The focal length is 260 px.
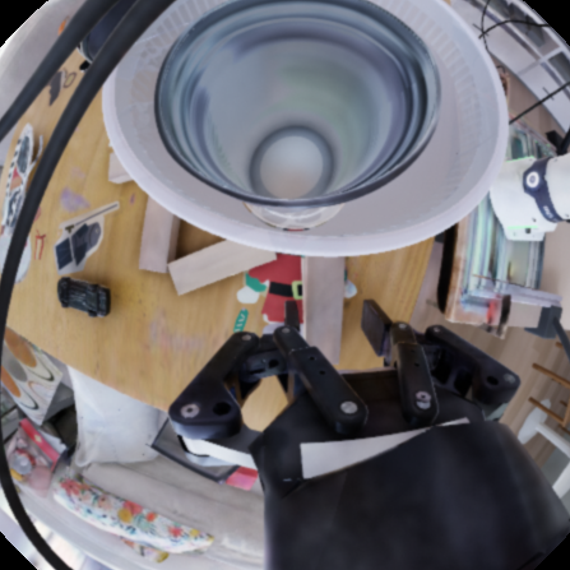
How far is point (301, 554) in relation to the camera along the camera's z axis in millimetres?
26

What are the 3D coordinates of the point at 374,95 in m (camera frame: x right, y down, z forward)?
(0.043, -0.091, 0.095)

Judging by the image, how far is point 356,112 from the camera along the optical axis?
0.390 ft

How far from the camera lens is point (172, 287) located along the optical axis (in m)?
0.189

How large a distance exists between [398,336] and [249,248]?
10.9 centimetres

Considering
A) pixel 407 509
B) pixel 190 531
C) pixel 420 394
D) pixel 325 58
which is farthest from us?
pixel 190 531

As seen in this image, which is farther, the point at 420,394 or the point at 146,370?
the point at 146,370

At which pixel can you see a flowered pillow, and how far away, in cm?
(182, 540), 60.4 cm

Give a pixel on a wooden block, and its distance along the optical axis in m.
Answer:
(225, 260), 0.172 m

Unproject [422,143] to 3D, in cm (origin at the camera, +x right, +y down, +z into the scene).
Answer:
(3.9, -4.1, 5.9)

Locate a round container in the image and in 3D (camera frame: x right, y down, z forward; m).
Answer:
(360,82), at (0.038, -0.102, 0.098)

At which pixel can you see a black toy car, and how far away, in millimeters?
(88, 300), 168 millimeters

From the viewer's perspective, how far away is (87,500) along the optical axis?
1.727ft

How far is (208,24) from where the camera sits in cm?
5.6

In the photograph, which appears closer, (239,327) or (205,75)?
(205,75)

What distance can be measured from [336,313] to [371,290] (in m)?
0.046

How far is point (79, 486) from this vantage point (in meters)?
0.545

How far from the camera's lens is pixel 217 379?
86 millimetres

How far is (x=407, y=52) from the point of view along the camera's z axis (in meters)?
0.063

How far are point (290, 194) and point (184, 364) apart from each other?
0.523ft

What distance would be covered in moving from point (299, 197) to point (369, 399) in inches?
5.63
